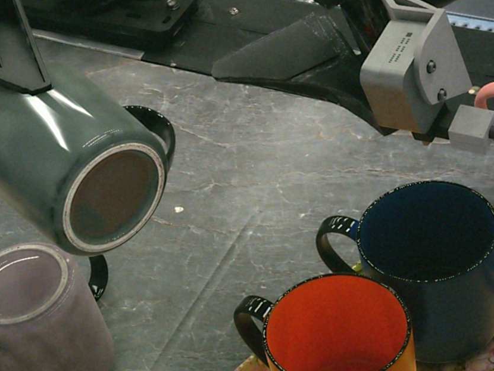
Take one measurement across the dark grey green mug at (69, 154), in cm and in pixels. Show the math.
Actual size ≈ 8.9 cm
Endpoints: (32, 226), (103, 91)
Size in pixels = √((103 − 32)² + (226 − 91)²) = 153 px
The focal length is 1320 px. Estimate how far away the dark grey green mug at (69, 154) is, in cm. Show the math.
Distance from the camera = focal length × actual size ÷ size in pixels = 1320 × 8.9 ÷ 153 = 76.8 cm
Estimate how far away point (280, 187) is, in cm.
102.1
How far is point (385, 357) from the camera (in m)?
0.853
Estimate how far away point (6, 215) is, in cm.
106.5
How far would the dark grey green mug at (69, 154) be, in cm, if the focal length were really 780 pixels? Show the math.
Distance from the camera = focal length × actual size ÷ size in pixels = 780 × 8.9 ÷ 153 = 45.4 cm
